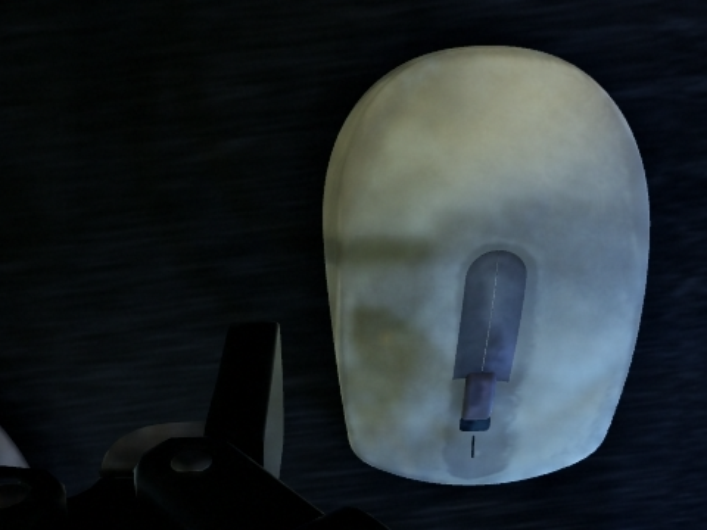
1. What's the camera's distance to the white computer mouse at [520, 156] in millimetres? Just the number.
183
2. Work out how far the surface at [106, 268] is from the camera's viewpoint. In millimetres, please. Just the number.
223
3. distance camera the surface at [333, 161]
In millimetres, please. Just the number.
198
